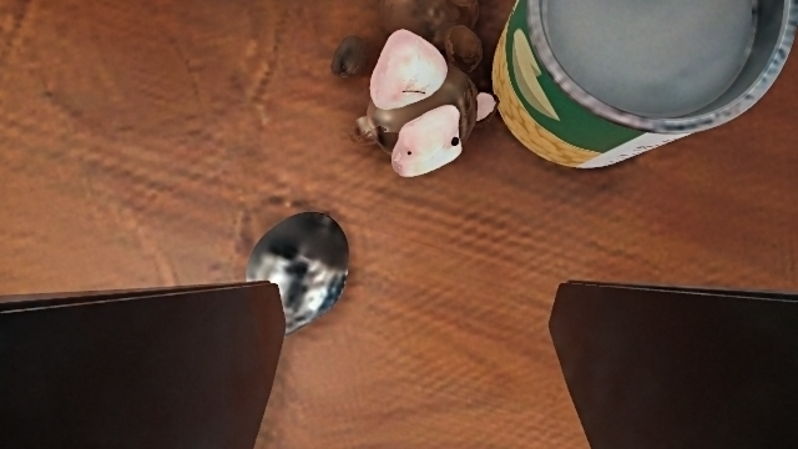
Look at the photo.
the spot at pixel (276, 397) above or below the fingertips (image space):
below
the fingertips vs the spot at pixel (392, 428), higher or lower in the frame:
higher
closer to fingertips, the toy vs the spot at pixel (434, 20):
toy
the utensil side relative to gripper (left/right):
left
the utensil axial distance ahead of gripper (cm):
5.3
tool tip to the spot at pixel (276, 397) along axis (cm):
3.7
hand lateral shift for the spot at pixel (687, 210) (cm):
9.8 to the right
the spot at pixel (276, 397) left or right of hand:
left
